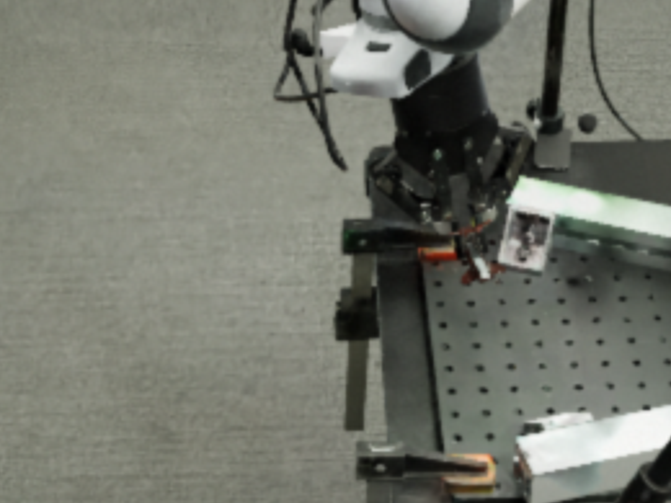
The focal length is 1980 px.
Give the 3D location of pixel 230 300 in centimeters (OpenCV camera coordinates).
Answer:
(-14.9, 7.0, 282.0)

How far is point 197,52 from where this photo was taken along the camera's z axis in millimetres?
3257

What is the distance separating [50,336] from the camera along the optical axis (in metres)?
2.77

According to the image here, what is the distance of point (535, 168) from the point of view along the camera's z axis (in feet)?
5.96

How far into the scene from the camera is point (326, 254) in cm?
289.3

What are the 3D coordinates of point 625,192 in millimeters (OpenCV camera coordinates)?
(261, -53, 1791)

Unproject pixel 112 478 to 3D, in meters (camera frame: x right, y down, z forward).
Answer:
(-0.290, 0.295, 2.570)

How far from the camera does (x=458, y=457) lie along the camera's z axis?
1504mm

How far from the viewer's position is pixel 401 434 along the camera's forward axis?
156.9 centimetres

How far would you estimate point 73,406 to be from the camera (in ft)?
8.74

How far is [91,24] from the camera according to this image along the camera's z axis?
331.6cm

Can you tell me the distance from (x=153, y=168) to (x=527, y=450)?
162.9cm

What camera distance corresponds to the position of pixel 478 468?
1.50 m
